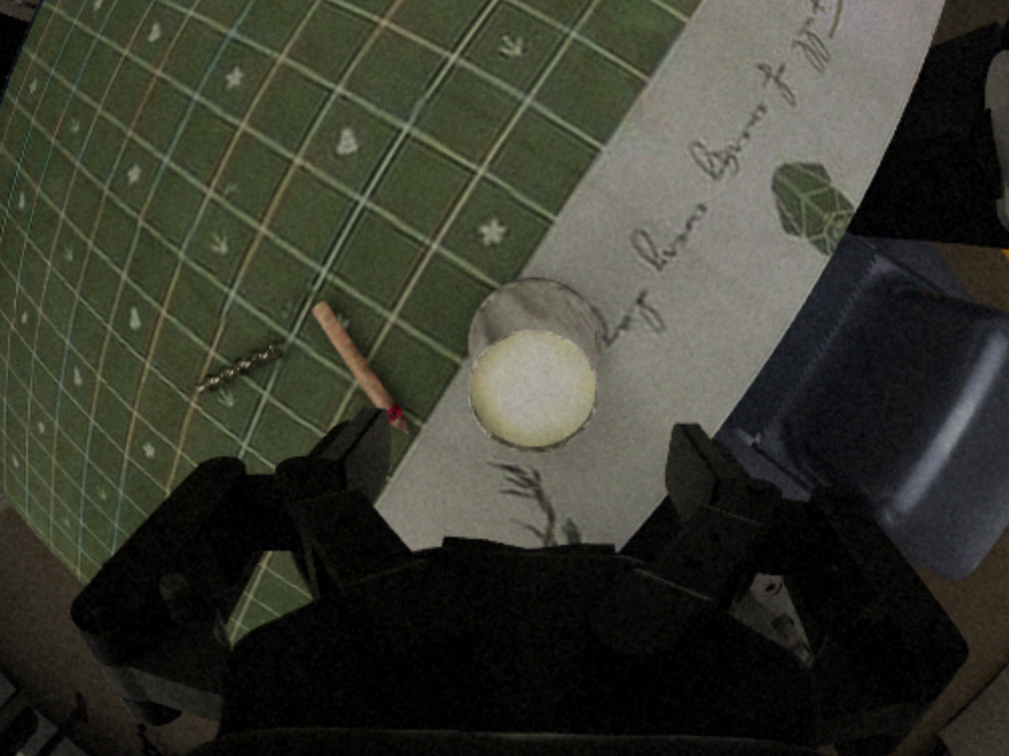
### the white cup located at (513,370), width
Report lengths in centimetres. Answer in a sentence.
It measures about 4.8 centimeters.

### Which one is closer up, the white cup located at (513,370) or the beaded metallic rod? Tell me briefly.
Should be the white cup.

